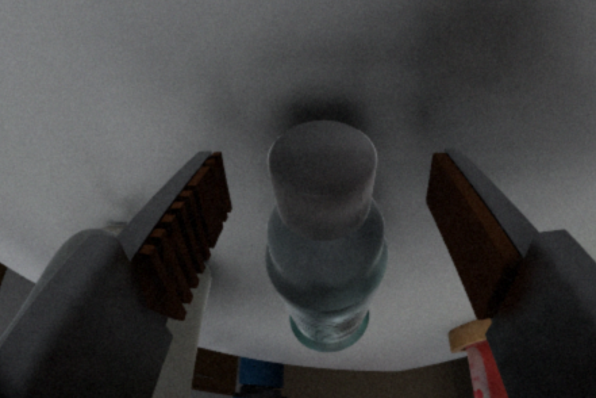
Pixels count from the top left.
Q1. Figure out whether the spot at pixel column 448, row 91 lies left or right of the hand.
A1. right

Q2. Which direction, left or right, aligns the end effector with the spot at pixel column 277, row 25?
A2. left

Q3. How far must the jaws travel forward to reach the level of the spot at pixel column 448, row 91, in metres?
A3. 0.017

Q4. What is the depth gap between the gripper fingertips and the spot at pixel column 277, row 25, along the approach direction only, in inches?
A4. 0.4

